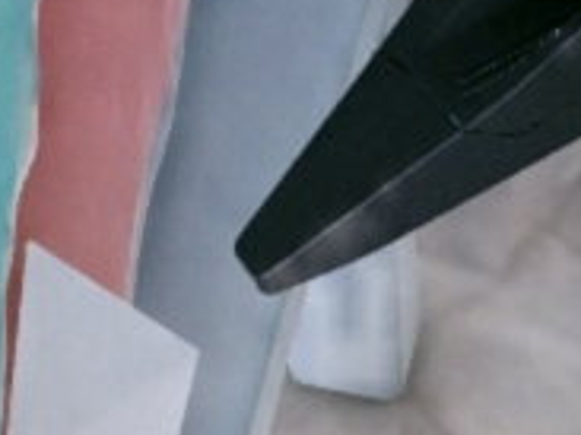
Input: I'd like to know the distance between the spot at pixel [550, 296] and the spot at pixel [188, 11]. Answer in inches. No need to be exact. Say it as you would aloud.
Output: Thirteen inches.
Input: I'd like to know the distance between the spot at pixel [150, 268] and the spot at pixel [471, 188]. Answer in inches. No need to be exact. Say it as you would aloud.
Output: Twelve inches.
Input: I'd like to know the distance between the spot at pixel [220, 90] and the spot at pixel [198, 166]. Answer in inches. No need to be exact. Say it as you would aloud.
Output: One inch.
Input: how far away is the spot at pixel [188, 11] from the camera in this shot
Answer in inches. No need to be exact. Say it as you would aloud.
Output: Twenty-seven inches.
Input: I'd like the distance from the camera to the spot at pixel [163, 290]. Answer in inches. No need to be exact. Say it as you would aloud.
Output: Twenty-five inches.
